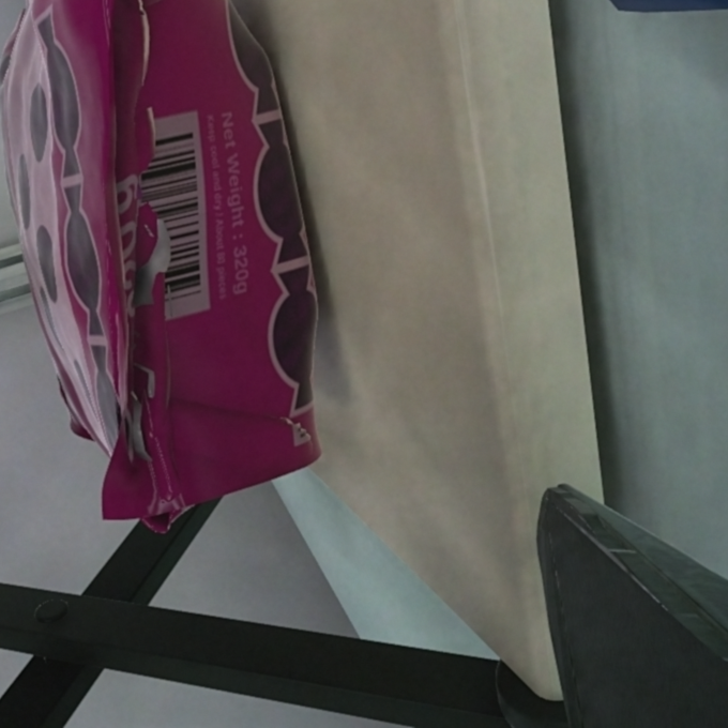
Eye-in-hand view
(1) Measure the sideways offset of the purple candy bag @ (207, 361) from the jaws. Reply in plain English.
Solution: For the purple candy bag @ (207, 361): 0.010 m to the left.
(2) Determine how far the end effector tips are from point (302, 334). Reply in plain English.
Solution: About 0.132 m straight-line.
(3) Sideways distance, fingertips to point (389, 372)? Reply in plain English.
Solution: Just about 0.033 m to the right.
(4) how far is point (59, 240) away from the gripper tips
Reply in plain English.
Solution: Roughly 0.129 m.
